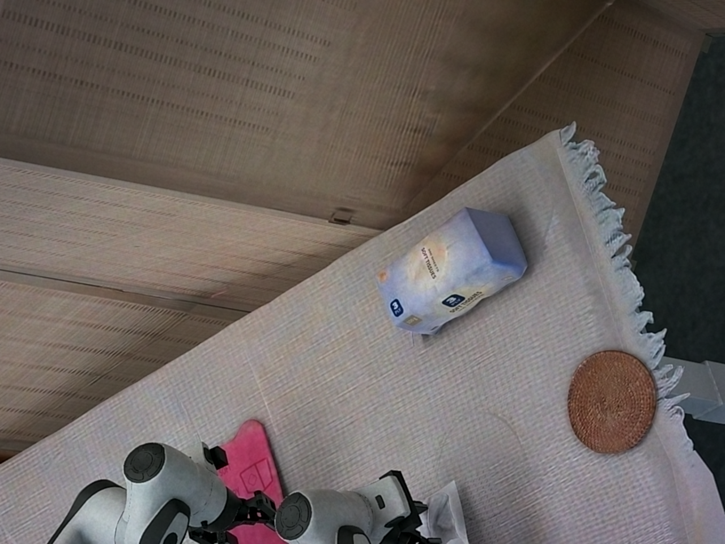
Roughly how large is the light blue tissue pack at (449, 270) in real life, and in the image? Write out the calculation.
Actual span ≈ 23.2 cm
Edges: (388, 312), (513, 228)
Apparent span = sqrt((513 - 388)^2 + (312 - 228)^2) = 151 px
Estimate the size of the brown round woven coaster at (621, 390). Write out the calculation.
Actual span ≈ 15.5 cm
Edges: (612, 350), (612, 453)
Apparent span = 453 - 350 = 103 px
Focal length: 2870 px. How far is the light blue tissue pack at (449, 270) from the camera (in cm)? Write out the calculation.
Distance from the camera = focal length * actual span / apparent span = 2870 * 23.2 / 151 = 441.0 cm
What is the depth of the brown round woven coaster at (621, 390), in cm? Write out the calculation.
Distance from the camera = focal length * actual span / apparent span = 2870 * 15.5 / 103 = 431.9 cm
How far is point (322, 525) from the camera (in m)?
4.109
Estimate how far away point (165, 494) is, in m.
4.273
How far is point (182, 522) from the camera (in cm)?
429.4
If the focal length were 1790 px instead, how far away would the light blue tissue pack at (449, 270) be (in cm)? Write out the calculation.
Distance from the camera = focal length * actual span / apparent span = 1790 * 23.2 / 151 = 275.0 cm
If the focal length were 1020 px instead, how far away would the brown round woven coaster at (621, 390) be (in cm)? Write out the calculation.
Distance from the camera = focal length * actual span / apparent span = 1020 * 15.5 / 103 = 153.5 cm
